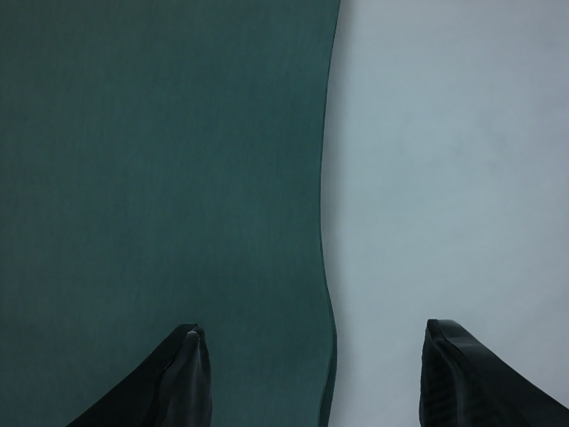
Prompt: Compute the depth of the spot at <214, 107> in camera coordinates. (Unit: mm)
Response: Somewhere near 147 mm.

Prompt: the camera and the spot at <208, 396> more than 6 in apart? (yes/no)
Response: no

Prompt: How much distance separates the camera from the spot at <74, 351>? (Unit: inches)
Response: That's 6.2 in.

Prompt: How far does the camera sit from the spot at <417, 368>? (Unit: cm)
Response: The depth is 16.9 cm.

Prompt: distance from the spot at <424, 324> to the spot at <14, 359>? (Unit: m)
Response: It comes to 0.114 m.

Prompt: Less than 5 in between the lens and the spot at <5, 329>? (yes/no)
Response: no

